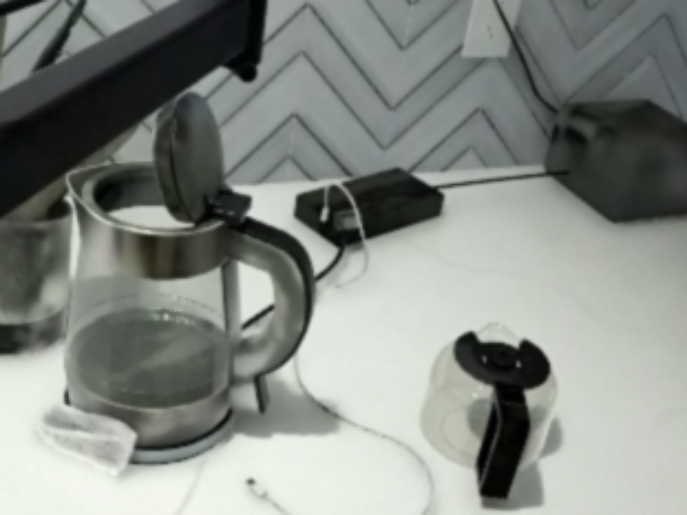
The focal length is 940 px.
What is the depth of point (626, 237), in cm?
135.0
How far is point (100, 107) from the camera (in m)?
0.278
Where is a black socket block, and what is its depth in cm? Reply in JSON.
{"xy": [381, 208], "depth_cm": 122.3}
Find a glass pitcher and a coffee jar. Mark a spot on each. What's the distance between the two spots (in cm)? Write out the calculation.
Glass pitcher: pixel (182, 317), depth ≈ 76.6 cm
Coffee jar: pixel (511, 390), depth ≈ 84.0 cm
Offset in the image plane ≈ 28.7 cm
Depth offset = 84.0 − 76.6 = 7.4 cm
Total distance = √(offset in the image plane² + depth offset²) = √(28.7² + 7.4²) = 29.6 cm
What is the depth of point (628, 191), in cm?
133.7
